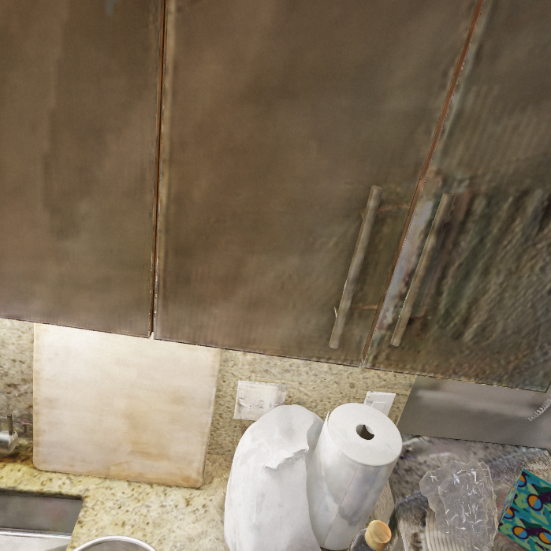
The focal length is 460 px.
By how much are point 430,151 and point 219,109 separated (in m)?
0.22

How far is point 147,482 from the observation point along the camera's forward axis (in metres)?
1.05

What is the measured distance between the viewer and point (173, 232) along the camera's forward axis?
0.52 m

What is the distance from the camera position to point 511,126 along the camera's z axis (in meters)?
0.45

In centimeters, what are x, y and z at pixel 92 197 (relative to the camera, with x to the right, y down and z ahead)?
(-19.4, -8.3, 50.2)

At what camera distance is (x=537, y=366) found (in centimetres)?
60.7

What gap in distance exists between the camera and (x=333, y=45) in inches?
16.67

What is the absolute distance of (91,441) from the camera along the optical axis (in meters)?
1.02

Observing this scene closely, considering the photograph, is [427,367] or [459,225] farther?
[427,367]

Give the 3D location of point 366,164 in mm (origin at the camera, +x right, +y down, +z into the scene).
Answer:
(95, -116, 477)

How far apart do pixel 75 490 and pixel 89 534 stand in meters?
0.11

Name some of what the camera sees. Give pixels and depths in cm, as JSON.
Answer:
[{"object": "wall cupboard door", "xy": [315, 161], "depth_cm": 47.7}, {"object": "white bag", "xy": [260, 537], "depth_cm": 84.6}]

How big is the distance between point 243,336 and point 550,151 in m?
0.40

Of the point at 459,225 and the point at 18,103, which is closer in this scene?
the point at 18,103

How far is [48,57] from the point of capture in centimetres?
43.6

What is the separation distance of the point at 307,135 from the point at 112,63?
0.19m

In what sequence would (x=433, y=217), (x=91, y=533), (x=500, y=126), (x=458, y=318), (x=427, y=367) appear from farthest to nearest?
(x=91, y=533), (x=427, y=367), (x=458, y=318), (x=433, y=217), (x=500, y=126)

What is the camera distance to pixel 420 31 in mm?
416
